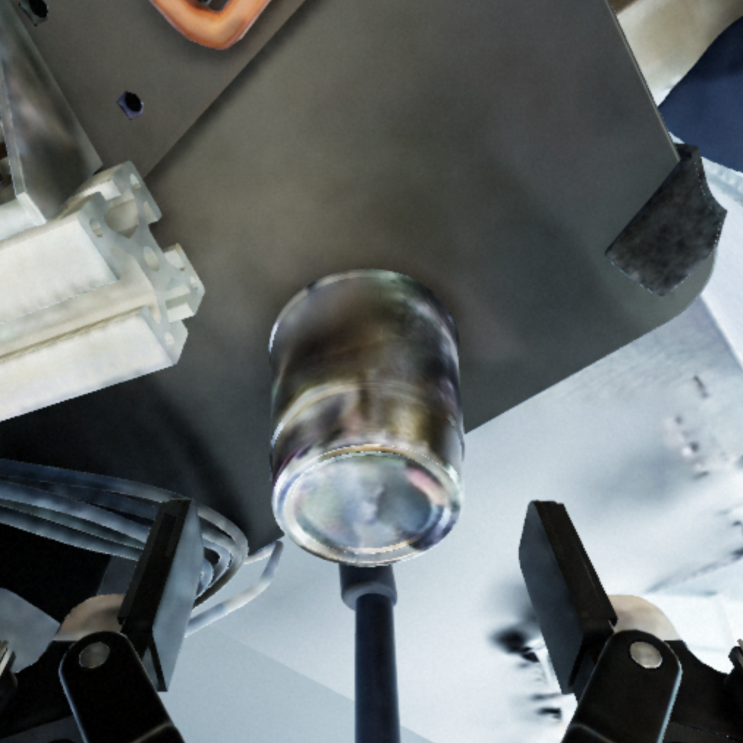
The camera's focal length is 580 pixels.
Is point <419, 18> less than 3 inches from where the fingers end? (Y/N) N
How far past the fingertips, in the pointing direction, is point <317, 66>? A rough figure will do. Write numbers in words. Two inches
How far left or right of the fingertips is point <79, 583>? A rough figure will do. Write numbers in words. Left: four inches
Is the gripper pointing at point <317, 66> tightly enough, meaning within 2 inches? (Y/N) N
